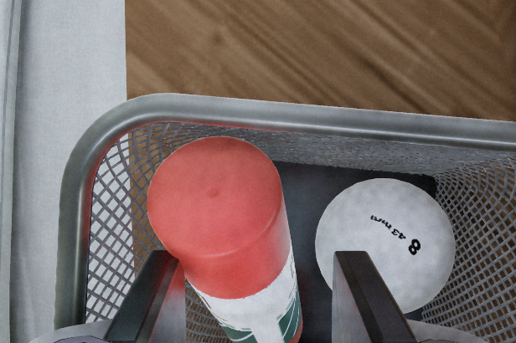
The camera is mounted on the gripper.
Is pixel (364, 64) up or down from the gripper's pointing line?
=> Up.
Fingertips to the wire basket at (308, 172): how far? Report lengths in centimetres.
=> 8.8 centimeters.
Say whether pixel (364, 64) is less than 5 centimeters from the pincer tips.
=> No.
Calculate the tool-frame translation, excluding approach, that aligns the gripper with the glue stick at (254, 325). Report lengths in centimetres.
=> Left: 0.1 centimeters, then down: 2.0 centimeters.
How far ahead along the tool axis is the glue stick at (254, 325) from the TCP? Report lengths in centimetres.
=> 2.5 centimeters.
